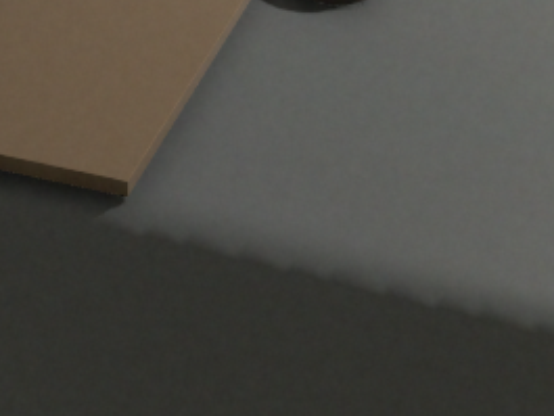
What's the distance to pixel (65, 132) from the camera position? Tell me briefly.

Approximately 28.1 centimetres.

Pixel (78, 124) and pixel (180, 13): which is further from the camera? Tell me briefly.

It's pixel (180, 13).

If I drew a straight line from pixel (42, 9) to pixel (78, 124), how long would it be? Tell me briefly.

Close to 6.6 centimetres.

